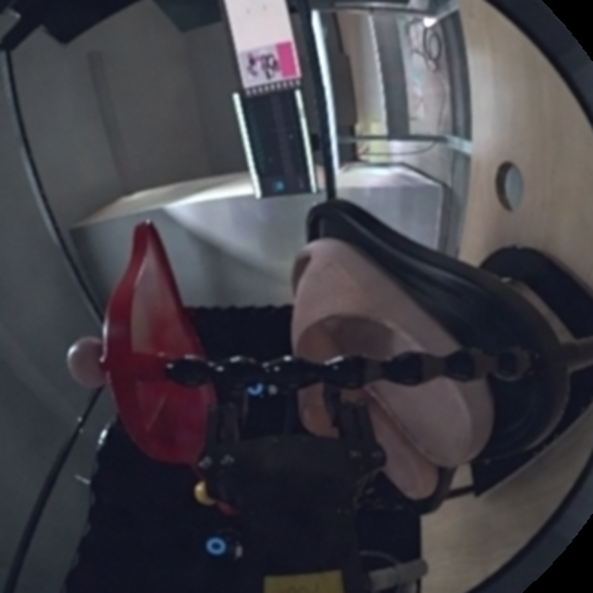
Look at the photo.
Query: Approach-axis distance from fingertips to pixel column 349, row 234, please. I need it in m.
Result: 0.110 m
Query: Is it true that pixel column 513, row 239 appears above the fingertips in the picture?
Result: yes
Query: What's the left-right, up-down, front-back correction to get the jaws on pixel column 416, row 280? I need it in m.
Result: 0.093 m to the right, 0.068 m up, 0.027 m forward
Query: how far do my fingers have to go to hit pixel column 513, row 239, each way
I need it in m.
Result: 0.238 m to the right, 0.103 m up, 0.064 m forward
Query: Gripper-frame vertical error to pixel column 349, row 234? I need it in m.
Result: 0.086 m up
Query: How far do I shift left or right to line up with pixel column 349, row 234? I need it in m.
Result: 0.065 m to the right
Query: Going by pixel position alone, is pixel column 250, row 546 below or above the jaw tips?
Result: below
